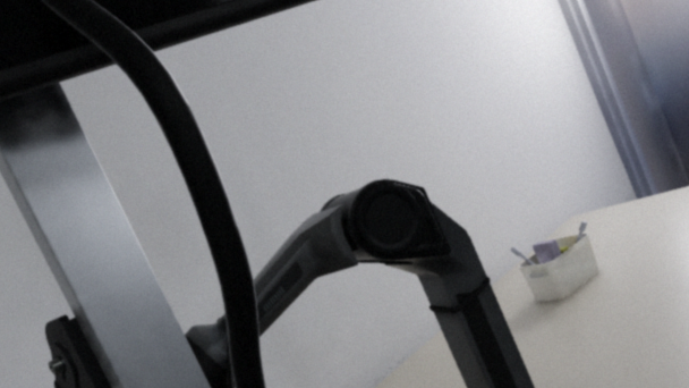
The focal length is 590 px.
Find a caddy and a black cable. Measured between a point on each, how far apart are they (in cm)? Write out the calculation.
Caddy: at (579, 258), depth ≈ 146.8 cm
Black cable: at (243, 329), depth ≈ 19.5 cm
Offset in the image plane ≈ 73.1 cm
Depth offset = 146.8 - 19.5 = 127.3 cm
Distance = sqrt(offset in the image plane^2 + depth offset^2) = sqrt(73.1^2 + 127.3^2) = 146.8 cm
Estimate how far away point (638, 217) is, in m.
1.80
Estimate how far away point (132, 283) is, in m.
0.27
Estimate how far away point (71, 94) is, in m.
1.11
